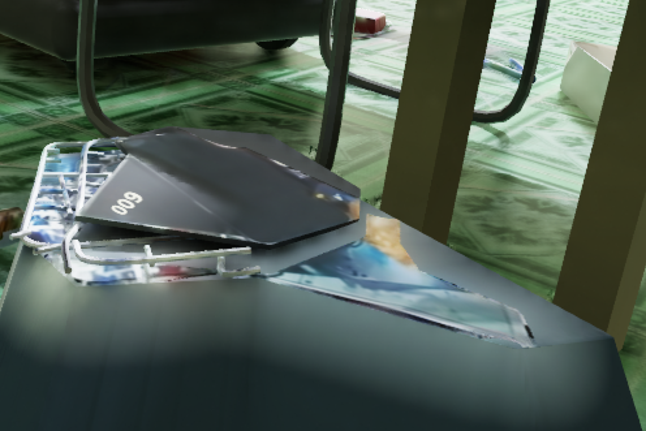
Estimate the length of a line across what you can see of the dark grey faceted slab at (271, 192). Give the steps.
Real size: about 14.3 cm
Endpoints: (114, 169), (359, 205)
Size in pixels = sqrt((359 - 114)^2 + (205 - 169)^2) = 248 px
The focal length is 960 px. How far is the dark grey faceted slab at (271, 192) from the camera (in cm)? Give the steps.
Distance from the camera = focal length * real size / size in pixels = 960 * 14.3 / 248 = 55.4 cm
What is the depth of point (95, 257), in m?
0.461
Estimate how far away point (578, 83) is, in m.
1.298
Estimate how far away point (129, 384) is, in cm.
42.1
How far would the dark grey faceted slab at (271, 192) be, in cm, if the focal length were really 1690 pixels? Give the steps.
Distance from the camera = focal length * real size / size in pixels = 1690 * 14.3 / 248 = 97.4 cm
